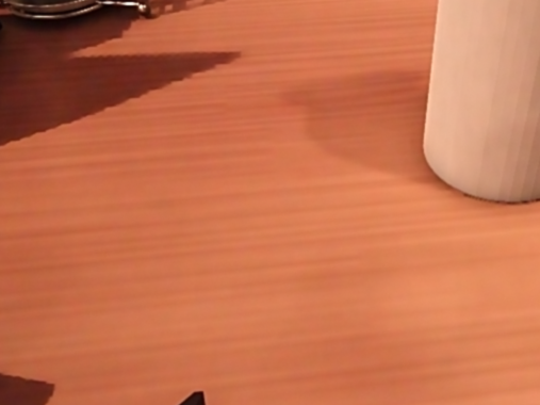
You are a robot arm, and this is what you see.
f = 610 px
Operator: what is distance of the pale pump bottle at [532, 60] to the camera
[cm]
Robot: 20.4
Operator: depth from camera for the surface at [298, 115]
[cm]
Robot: 31.1
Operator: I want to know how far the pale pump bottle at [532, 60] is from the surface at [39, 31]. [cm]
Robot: 30.2
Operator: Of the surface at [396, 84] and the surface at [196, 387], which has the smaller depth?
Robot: surface at [196, 387]
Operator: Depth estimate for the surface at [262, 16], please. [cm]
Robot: 38.9
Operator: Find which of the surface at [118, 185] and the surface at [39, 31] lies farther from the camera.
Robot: surface at [39, 31]
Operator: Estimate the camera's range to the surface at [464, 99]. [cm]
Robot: 22.9
